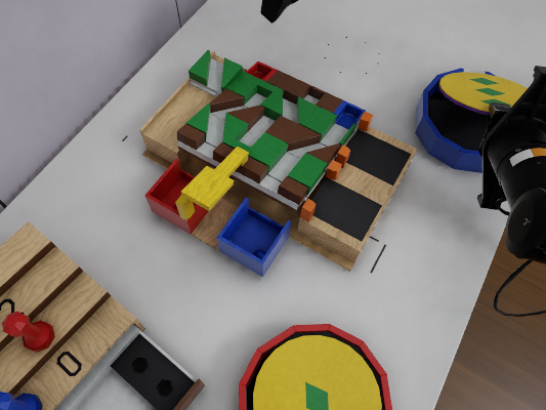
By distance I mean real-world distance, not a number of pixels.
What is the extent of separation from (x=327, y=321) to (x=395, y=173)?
20.1 centimetres

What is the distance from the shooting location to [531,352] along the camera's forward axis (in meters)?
1.252

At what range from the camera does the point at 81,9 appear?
0.590 metres

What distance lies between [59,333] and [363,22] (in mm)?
645

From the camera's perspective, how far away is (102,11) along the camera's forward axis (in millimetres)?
624

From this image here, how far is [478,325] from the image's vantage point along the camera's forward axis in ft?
4.209

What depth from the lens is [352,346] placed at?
48.9 cm

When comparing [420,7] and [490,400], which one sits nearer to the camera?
[420,7]

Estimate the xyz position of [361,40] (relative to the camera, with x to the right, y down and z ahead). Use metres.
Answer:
(0.142, -0.266, 0.754)

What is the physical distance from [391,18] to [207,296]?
552mm

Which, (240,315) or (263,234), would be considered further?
(263,234)

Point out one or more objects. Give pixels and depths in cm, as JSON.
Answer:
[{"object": "maze", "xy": [226, 205], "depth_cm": 59.9}, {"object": "green block", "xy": [306, 173], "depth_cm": 54.2}, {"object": "red pawn", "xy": [37, 338], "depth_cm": 44.6}, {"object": "slant tile", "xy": [209, 69], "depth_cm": 64.8}]

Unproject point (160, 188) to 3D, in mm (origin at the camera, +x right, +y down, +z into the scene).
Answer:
(-140, -21, 577)

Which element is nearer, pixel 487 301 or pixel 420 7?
pixel 420 7

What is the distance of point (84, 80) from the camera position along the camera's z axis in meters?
0.654

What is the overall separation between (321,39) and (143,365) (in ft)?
1.815

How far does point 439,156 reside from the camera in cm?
63.7

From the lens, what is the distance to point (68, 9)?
1.876 ft
